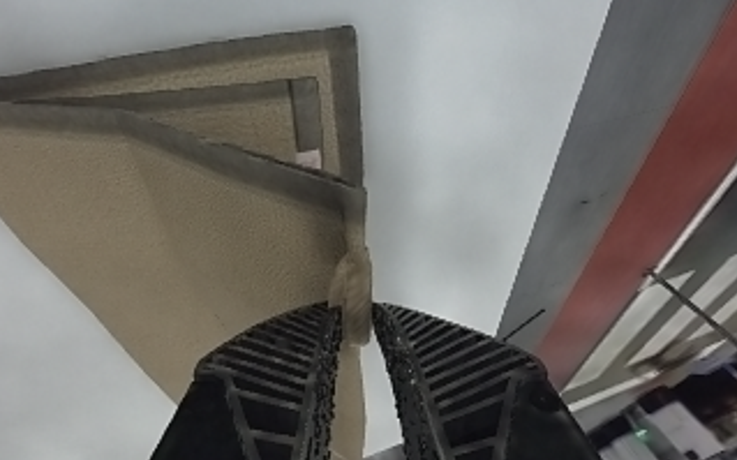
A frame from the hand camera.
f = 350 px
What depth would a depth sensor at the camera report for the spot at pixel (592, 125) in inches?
59.8
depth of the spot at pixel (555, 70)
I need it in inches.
9.6
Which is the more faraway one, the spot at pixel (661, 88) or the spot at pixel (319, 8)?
spot at pixel (661, 88)
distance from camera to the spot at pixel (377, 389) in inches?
20.9
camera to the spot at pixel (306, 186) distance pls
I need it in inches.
3.8
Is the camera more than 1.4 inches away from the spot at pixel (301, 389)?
Yes
